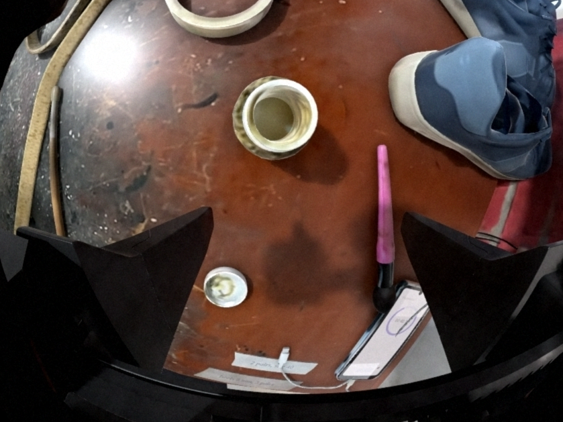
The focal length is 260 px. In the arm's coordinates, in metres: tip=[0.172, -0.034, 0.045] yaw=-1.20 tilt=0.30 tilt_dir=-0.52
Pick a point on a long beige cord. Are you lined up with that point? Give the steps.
Long beige cord: at (29, 177)
Spot straight below the gripper: (272, 179)
Offset right in the image ≈ -0.241 m
Offset up in the image ≈ 0.005 m
Image right, in the arm's axes = (cos(yaw), sin(yaw)) = (cos(-1.20), sin(-1.20)) = (0.362, -0.932)
Image up, in the arm's axes = (-sin(yaw), cos(yaw)) = (0.932, 0.362)
Move = offset right × image right + offset up × image up = -0.241 × (0.362, -0.932) + 0.005 × (0.932, 0.362) = (-0.083, 0.226) m
Goal = tip + move = (0.172, -0.034) + (-0.083, 0.226) = (0.089, 0.192) m
Length of the move = √((-0.083)² + 0.226²) = 0.241 m
Lined up (within 0.02 m)? 0.241 ≥ 0.02, so no
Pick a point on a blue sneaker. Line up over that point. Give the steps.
Blue sneaker: at (453, 93)
Spot straight below the gripper: (272, 179)
Offset right in the image ≈ 0.116 m
Offset up in the image ≈ 0.074 m
Image right, in the arm's axes = (cos(yaw), sin(yaw)) = (cos(-1.20), sin(-1.20)) = (0.362, -0.932)
Image up, in the arm's axes = (-sin(yaw), cos(yaw)) = (0.932, 0.362)
Move = offset right × image right + offset up × image up = 0.116 × (0.362, -0.932) + 0.074 × (0.932, 0.362) = (0.111, -0.081) m
Goal = tip + move = (0.172, -0.034) + (0.111, -0.081) = (0.283, -0.115) m
Length of the move = √(0.111² + (-0.081)²) = 0.137 m
Lined up already (within 0.02 m)? 0.137 ≥ 0.02, so no
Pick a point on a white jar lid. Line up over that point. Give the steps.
White jar lid: at (223, 294)
Spot straight below the gripper: (272, 179)
Offset right in the image ≈ -0.048 m
Offset up in the image ≈ -0.109 m
Image right, in the arm's axes = (cos(yaw), sin(yaw)) = (cos(-1.20), sin(-1.20)) = (0.362, -0.932)
Image up, in the arm's axes = (-sin(yaw), cos(yaw)) = (0.932, 0.362)
Move = offset right × image right + offset up × image up = -0.048 × (0.362, -0.932) + (-0.109) × (0.932, 0.362) = (-0.119, 0.005) m
Goal = tip + move = (0.172, -0.034) + (-0.119, 0.005) = (0.053, -0.029) m
Length of the move = √((-0.119)² + 0.005²) = 0.119 m
Lined up already (within 0.02 m)? 0.119 ≥ 0.02, so no
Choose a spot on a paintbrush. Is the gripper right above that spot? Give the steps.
Paintbrush: at (54, 94)
Spot straight below the gripper: (272, 179)
Offset right in the image ≈ -0.201 m
Offset up in the image ≈ 0.078 m
Image right, in the arm's axes = (cos(yaw), sin(yaw)) = (cos(-1.20), sin(-1.20)) = (0.362, -0.932)
Image up, in the arm's axes = (-sin(yaw), cos(yaw)) = (0.932, 0.362)
Move = offset right × image right + offset up × image up = -0.201 × (0.362, -0.932) + 0.078 × (0.932, 0.362) = (0.000, 0.216) m
Goal = tip + move = (0.172, -0.034) + (0.000, 0.216) = (0.172, 0.182) m
Length of the move = √(0.000² + 0.216²) = 0.216 m
Lined up (within 0.02 m)? 0.216 ≥ 0.02, so no
